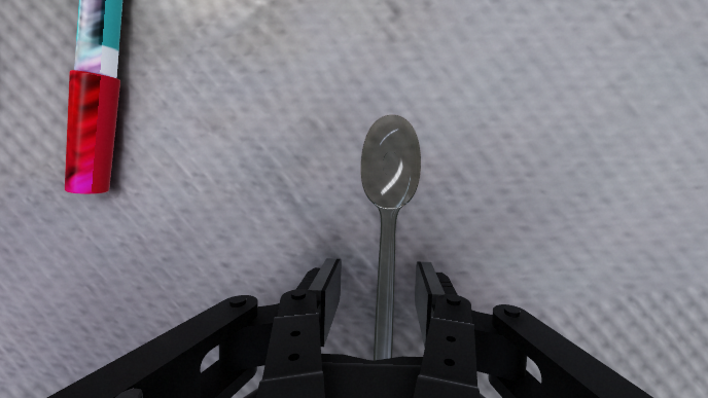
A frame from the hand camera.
**closer to camera: the spot at (328, 319) or the spot at (256, 150)?
A) the spot at (256, 150) B) the spot at (328, 319)**
B)

**Judging from the image, how far is the gray spoon @ (393, 153) from the spot at (328, 319)?
A) 5.8 in B) 3.1 in**
B)

**So how far away from us is the spot at (207, 300) in this picture?
A) 1.8 in B) 7.1 in C) 13.9 in D) 3.6 in**
B)

